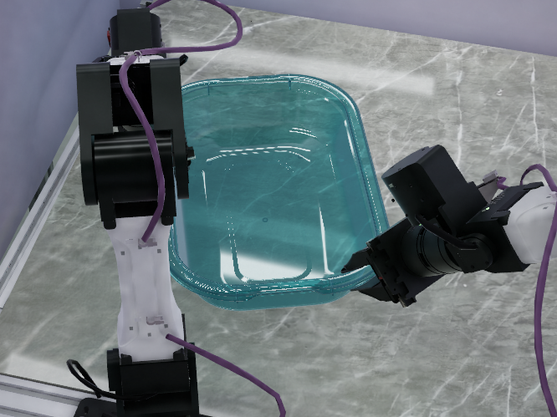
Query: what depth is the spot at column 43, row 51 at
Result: about 1.79 meters
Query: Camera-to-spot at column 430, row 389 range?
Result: about 1.52 meters
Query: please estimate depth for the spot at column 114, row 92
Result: about 1.23 meters
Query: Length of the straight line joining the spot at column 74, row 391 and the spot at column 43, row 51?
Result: about 0.49 meters
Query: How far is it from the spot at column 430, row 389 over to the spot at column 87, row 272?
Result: about 0.43 meters
